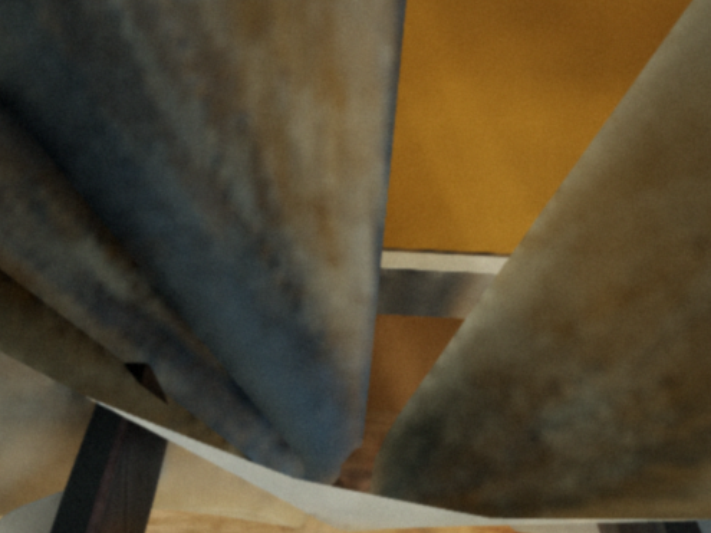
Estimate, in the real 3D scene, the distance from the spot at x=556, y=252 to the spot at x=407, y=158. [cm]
Around 47.2 cm.
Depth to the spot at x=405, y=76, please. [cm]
I'd estimate 64.2 cm.
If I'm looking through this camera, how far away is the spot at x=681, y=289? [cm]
Its depth is about 6.2 cm.
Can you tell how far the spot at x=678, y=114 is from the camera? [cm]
About 8.7 cm from the camera.
